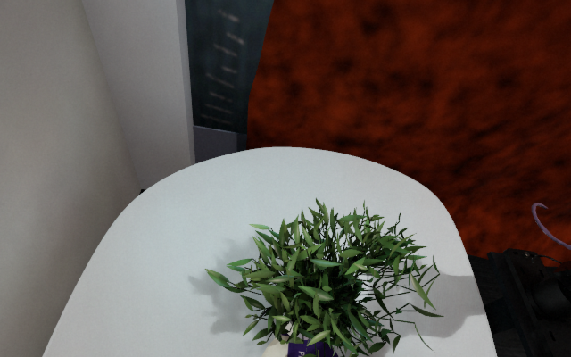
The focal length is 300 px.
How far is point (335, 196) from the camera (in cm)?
63.2
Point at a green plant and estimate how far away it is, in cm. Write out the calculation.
Position in the image: (321, 315)
Opposite edges: (316, 199), (329, 347)
Span in the image = sqrt((329 - 316)^2 + (347 - 199)^2) = 149 px
Actual span: about 15.5 cm
Depth = focal length * actual span / span in the image = 300 * 15.5 / 149 = 31.2 cm
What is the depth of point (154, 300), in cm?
44.8
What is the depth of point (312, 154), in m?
0.70
